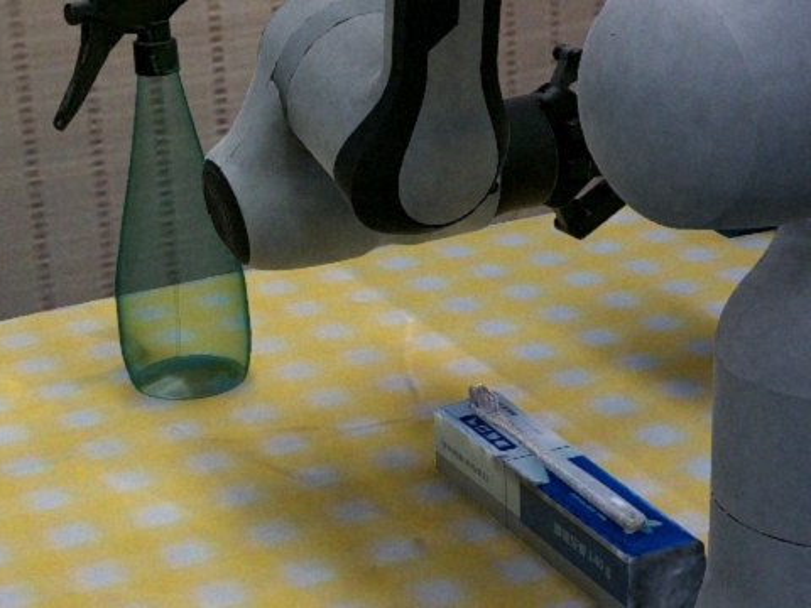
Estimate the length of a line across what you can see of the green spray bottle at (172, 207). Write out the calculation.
Actual span ~ 23.1 cm
Opposite edges: (159, 76), (191, 399)
Apparent span = sqrt((191 - 159)**2 + (399 - 76)**2) = 325 px
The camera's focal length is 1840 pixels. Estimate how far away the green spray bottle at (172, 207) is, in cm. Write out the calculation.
Distance = focal length * actual span / apparent span = 1840 * 23.1 / 325 = 130.8 cm
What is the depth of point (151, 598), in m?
1.052
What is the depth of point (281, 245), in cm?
110.6
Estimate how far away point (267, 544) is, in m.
1.103
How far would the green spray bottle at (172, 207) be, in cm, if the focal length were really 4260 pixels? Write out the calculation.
Distance = focal length * actual span / apparent span = 4260 * 23.1 / 325 = 302.8 cm
